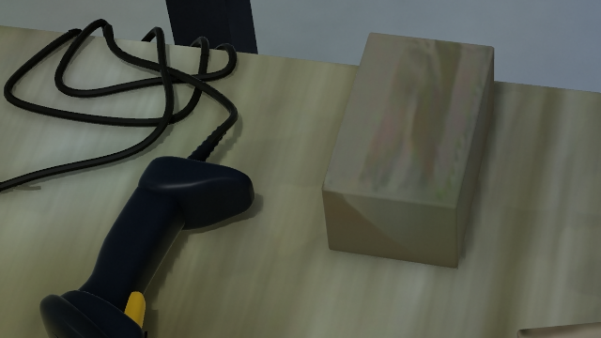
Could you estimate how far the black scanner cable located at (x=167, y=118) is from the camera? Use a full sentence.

The black scanner cable located at (x=167, y=118) has a depth from the camera of 1017 mm.

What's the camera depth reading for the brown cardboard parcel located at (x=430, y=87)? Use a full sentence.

The brown cardboard parcel located at (x=430, y=87) has a depth from the camera of 949 mm.

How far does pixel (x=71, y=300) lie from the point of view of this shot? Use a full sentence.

Pixel (x=71, y=300) sits 882 mm from the camera.

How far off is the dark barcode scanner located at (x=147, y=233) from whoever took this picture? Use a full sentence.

The z-distance from the camera to the dark barcode scanner located at (x=147, y=233) is 922 mm.

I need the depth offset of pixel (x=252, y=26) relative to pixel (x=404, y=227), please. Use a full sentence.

The difference in camera distance, pixel (x=252, y=26) minus pixel (x=404, y=227), is 425 mm.

